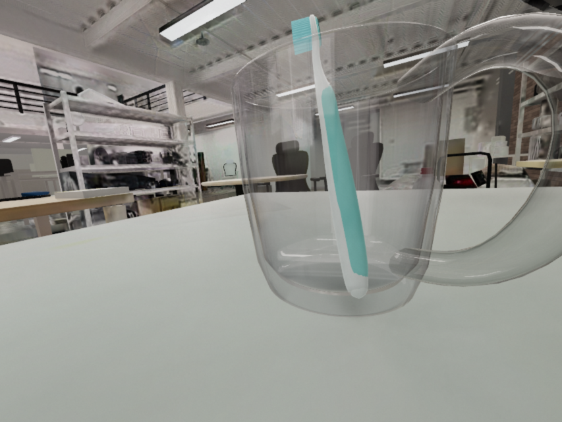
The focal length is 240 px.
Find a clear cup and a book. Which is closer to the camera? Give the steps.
Clear cup: pixel (327, 159), depth ≈ 6.5 cm
Book: pixel (95, 192), depth ≈ 96.3 cm
Compare the depths: 6.5 < 96.3
Closer to the camera: clear cup
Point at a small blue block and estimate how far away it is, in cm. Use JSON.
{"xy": [29, 197], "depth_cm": 123.3}
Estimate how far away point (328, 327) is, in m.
0.08
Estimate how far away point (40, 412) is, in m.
0.06
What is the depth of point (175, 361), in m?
0.07
